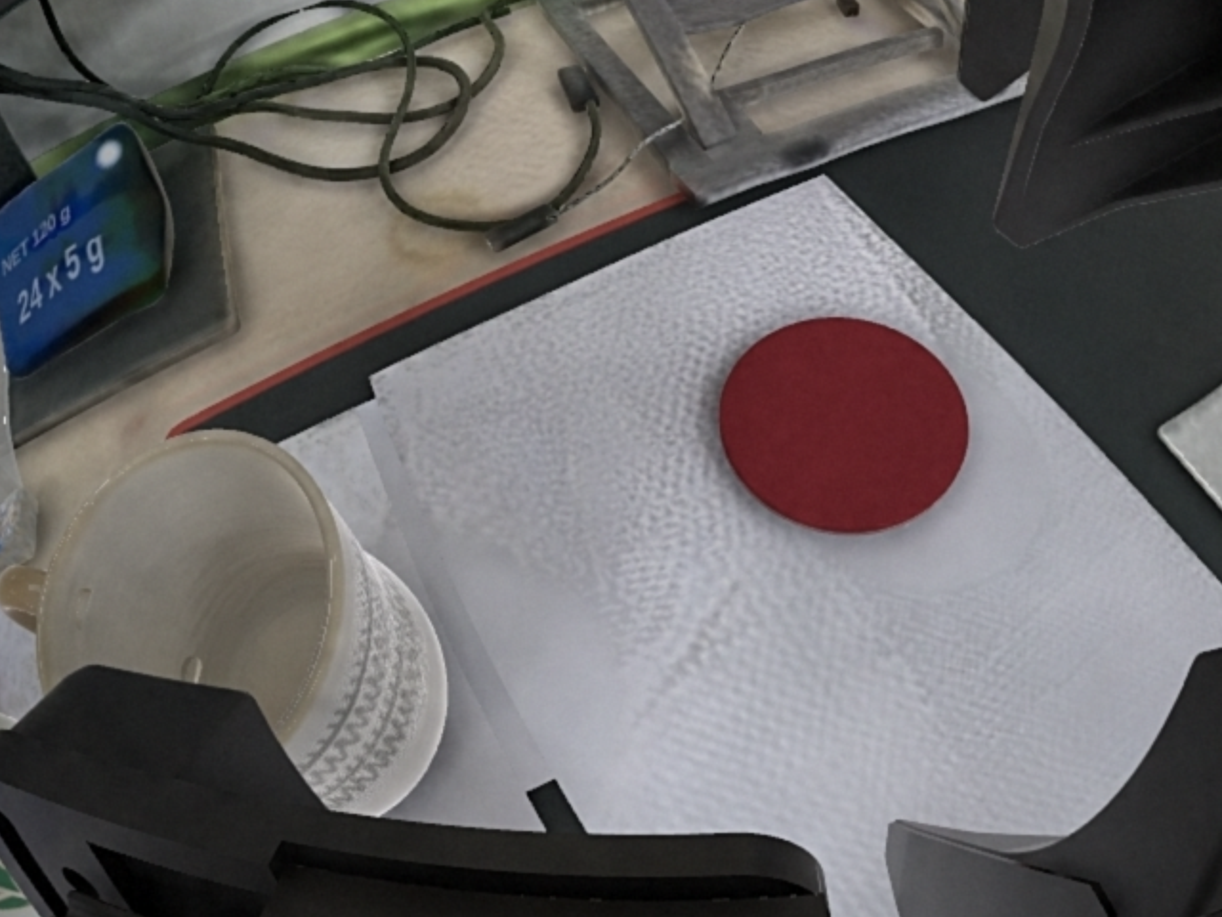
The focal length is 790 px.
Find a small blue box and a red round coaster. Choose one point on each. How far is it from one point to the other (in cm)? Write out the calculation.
Small blue box: at (60, 295), depth ≈ 27.3 cm
Red round coaster: at (804, 386), depth ≈ 27.1 cm
Gap across the image ≈ 33.8 cm
Depth gap = 27.3 - 27.1 = 0.2 cm
Distance = √(gap across the image² + depth gap²) = √(33.8² + 0.2²) = 33.8 cm
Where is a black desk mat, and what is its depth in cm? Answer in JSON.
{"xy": [1213, 268], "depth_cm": 32.3}
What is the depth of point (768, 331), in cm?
29.5
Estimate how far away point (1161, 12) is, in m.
0.118
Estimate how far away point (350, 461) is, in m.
0.259
